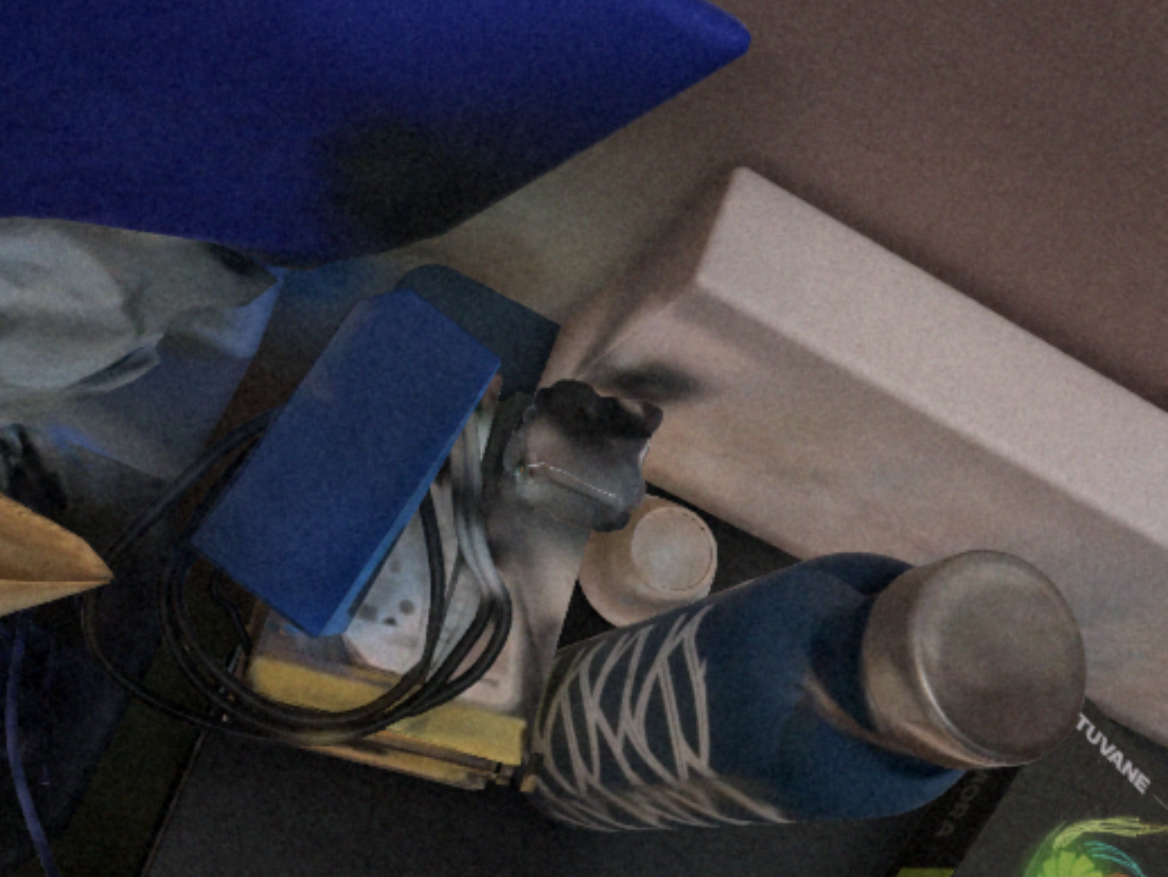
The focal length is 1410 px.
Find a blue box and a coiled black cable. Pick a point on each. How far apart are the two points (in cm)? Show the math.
Blue box: at (400, 415), depth ≈ 45.7 cm
Coiled black cable: at (280, 718), depth ≈ 48.5 cm
Offset across the image ≈ 10.8 cm
Depth offset = 48.5 - 45.7 = 2.8 cm
Straight-line distance = √(offset across the image² + depth offset²) = √(10.8² + 2.8²) = 11.2 cm
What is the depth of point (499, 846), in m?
0.552
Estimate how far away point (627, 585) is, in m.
0.544
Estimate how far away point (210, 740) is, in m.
0.523
